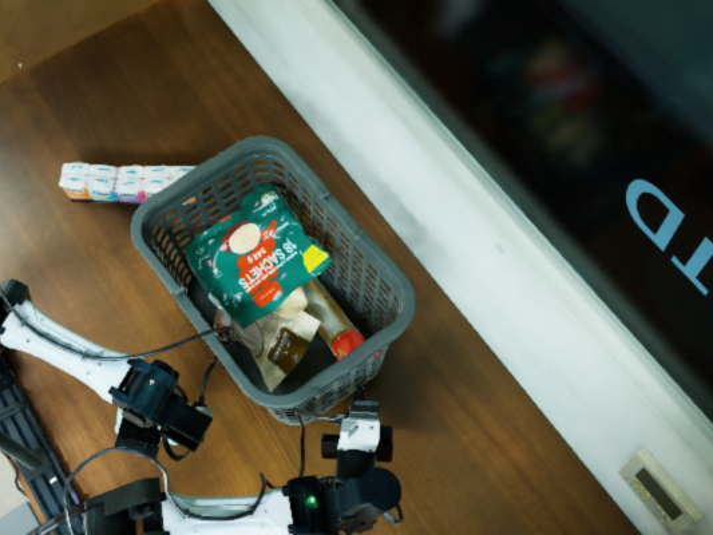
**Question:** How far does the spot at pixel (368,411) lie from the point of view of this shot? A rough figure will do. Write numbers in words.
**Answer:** one hundred twenty-six centimetres

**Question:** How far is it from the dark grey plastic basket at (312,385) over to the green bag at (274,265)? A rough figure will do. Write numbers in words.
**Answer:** twenty-six centimetres

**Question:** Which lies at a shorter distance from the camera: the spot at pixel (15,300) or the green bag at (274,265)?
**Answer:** the spot at pixel (15,300)

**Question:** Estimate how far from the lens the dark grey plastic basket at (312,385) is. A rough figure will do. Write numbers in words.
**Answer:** one hundred thirty-six centimetres

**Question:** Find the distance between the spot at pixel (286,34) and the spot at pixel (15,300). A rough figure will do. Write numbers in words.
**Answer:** seventy-four centimetres

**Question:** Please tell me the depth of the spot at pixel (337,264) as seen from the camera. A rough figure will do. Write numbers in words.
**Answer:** one hundred sixty-three centimetres

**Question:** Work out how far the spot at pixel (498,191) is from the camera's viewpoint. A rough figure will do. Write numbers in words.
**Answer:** one hundred thirty-seven centimetres

